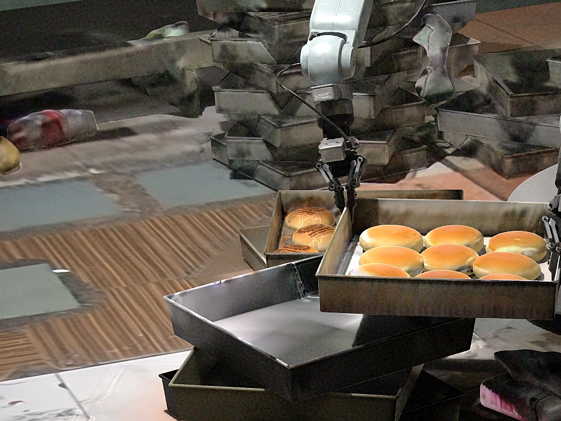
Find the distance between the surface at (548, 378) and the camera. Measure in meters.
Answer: 3.98 metres
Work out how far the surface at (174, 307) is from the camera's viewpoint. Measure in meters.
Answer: 3.95 metres
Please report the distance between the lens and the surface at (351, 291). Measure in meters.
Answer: 3.71 metres
